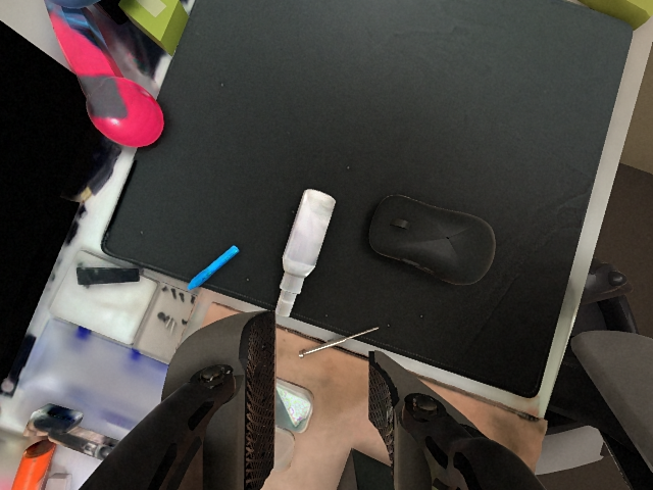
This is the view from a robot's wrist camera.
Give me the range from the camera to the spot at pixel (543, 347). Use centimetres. 20.4
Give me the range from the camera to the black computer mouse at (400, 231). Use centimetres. 18.1
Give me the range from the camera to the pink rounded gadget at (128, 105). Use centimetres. 17.4
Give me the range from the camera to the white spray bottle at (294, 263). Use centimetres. 17.6
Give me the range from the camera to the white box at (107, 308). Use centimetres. 20.0
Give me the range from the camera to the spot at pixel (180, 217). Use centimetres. 20.7
